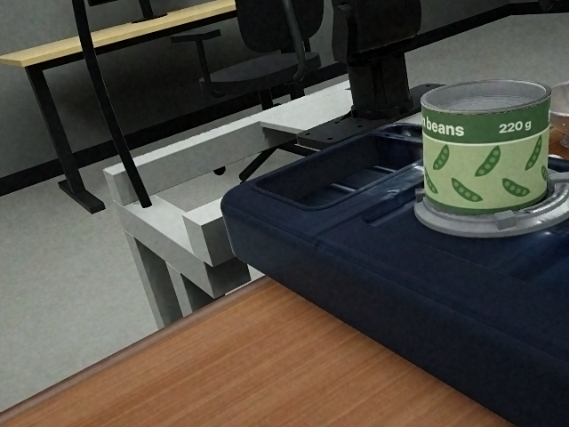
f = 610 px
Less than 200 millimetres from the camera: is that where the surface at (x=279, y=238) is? no
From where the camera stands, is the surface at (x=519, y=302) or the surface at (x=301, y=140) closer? the surface at (x=519, y=302)
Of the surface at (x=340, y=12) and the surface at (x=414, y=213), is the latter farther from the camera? no
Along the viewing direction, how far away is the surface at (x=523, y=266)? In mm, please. ~272 millimetres
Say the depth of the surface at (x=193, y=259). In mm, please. ~554 millimetres
